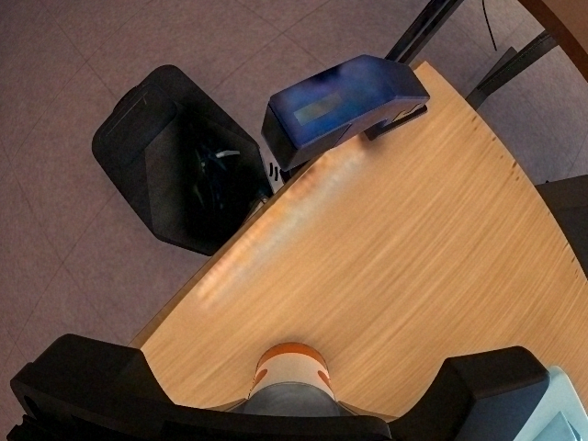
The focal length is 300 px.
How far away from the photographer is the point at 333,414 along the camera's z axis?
0.383 ft

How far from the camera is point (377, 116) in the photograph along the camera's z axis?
13.8cm

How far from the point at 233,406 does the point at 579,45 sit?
281 mm

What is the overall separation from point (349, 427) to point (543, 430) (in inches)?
6.58

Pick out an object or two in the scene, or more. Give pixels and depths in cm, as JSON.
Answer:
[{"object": "cylindrical container", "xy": [271, 363], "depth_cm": 15.0}]

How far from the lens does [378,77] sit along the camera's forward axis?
0.121 m

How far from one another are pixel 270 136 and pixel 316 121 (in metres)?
0.031

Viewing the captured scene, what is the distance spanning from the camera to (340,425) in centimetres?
3.1

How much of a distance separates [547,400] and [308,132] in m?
0.178

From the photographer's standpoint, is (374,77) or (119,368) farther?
(374,77)

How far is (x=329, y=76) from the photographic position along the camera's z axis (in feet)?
0.397

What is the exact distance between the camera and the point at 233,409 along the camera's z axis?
0.333ft

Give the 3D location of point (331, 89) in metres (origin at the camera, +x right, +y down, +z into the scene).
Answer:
(0.016, -0.056, 0.121)

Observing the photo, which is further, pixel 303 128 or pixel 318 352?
pixel 318 352

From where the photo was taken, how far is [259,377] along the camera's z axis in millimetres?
140

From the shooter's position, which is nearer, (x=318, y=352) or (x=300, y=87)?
(x=300, y=87)

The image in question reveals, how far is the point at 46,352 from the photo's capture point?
38mm

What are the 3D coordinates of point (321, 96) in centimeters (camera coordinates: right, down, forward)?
(1.1, -5.2, 12.1)
